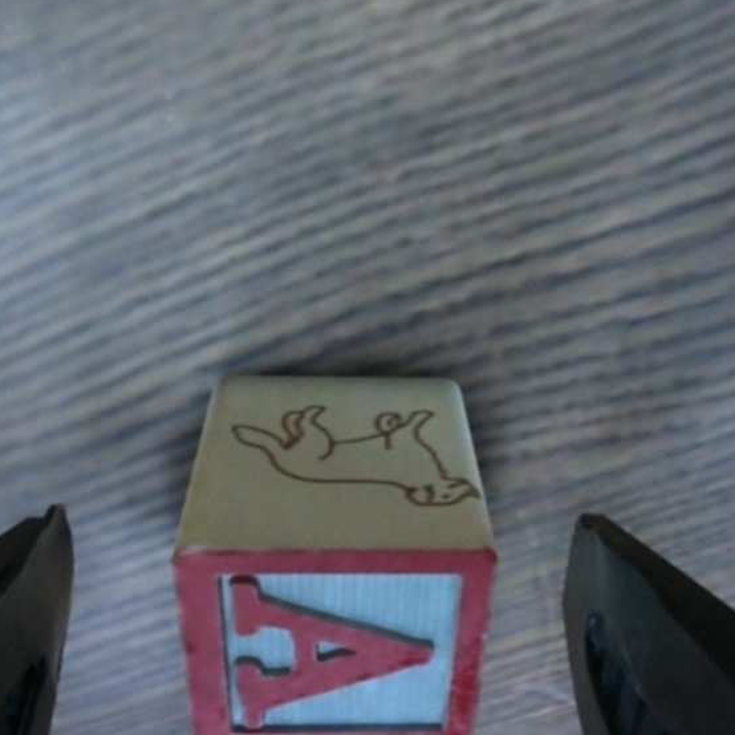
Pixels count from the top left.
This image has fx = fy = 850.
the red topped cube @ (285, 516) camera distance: 3 inches.
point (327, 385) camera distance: 4 inches.
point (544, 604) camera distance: 5 inches.
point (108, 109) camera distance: 3 inches.
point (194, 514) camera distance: 3 inches.
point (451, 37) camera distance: 3 inches.
